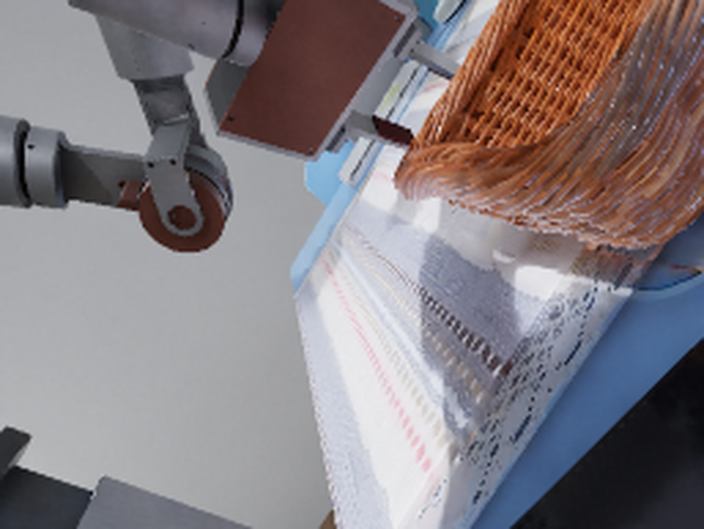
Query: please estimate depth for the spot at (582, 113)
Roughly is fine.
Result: about 15 centimetres
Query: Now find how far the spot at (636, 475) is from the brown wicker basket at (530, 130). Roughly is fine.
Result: about 22 centimetres
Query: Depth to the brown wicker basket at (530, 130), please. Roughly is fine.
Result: about 32 centimetres
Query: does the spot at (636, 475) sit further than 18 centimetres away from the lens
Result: no
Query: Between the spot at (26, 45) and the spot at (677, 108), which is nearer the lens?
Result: the spot at (677, 108)
